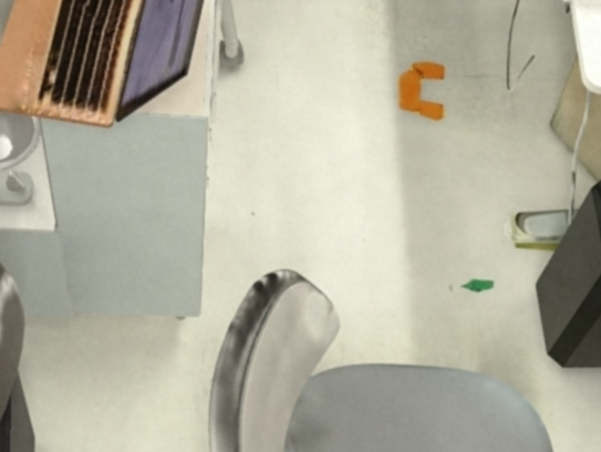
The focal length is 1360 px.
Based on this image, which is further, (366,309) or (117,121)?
(366,309)

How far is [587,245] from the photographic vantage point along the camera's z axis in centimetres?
255.1

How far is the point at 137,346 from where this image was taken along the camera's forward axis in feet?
9.205

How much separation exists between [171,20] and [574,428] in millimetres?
1304

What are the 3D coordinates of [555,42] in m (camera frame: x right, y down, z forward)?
(0.614, -0.443, 3.260)

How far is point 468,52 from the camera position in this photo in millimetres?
3224

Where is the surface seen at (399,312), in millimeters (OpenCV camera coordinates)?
(209, 185, 2889)

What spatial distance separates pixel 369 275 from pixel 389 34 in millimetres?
639

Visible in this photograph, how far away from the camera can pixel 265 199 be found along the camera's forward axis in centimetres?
299.0

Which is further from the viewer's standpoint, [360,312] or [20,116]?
[360,312]

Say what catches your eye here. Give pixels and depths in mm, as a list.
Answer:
- laptop [41,72]: 2082 mm

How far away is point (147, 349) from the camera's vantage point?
2.804m

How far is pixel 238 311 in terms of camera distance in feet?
6.182

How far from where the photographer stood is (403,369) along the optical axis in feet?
7.661

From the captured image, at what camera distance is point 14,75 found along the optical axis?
6.809 ft

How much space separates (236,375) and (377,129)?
1326mm

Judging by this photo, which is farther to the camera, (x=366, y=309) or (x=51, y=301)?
(x=366, y=309)

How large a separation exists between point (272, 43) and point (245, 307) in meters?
1.403
